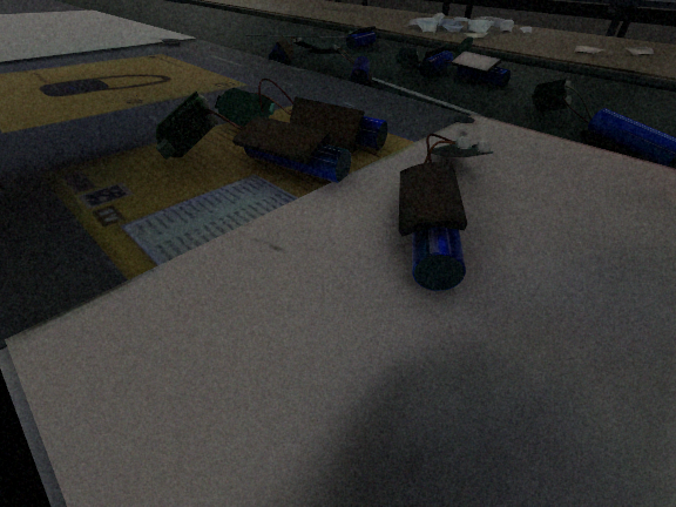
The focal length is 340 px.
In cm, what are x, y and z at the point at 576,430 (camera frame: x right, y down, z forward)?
(6.8, 5.0, 9.3)

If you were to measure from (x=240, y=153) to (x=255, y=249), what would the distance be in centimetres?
11.0

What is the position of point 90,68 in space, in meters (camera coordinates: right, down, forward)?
(-0.277, -0.209, 0.401)

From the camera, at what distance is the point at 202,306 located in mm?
129

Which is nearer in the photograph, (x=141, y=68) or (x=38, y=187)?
(x=38, y=187)

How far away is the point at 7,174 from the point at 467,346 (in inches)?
10.56

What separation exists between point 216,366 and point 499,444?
0.282ft

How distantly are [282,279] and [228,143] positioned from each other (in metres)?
0.15

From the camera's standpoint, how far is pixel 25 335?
0.394ft

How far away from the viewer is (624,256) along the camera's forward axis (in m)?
0.15

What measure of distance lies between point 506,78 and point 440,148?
11.62 inches

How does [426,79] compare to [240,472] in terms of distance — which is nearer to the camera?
[240,472]

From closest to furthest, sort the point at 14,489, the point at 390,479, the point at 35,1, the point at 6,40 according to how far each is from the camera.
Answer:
the point at 390,479 < the point at 6,40 < the point at 14,489 < the point at 35,1

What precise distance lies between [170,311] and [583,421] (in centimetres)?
13.8

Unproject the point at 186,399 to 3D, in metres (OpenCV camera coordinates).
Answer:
(-0.044, 0.043, 0.102)

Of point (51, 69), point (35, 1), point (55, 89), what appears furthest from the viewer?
point (35, 1)

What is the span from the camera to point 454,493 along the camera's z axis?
0.271 ft

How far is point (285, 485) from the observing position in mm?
85

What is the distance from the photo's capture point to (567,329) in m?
0.12

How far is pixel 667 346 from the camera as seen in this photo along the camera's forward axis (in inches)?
4.45

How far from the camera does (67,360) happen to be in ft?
0.37

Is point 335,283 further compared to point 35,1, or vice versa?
point 35,1

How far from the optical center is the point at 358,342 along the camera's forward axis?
0.12 metres
